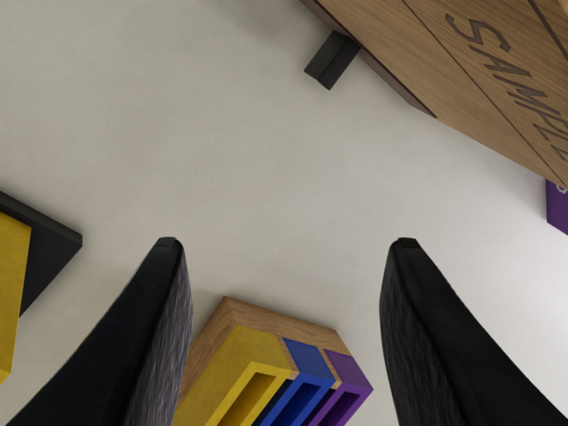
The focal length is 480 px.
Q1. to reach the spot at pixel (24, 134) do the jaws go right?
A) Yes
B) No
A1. B

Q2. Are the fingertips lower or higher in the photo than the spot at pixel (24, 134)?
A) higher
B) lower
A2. B

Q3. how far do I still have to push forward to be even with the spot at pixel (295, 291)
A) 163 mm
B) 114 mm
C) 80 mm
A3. A

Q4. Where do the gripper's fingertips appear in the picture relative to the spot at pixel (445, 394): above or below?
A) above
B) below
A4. A

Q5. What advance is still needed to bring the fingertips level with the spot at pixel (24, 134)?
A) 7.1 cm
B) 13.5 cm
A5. B

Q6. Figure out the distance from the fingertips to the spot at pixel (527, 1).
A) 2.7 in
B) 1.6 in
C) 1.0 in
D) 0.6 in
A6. A

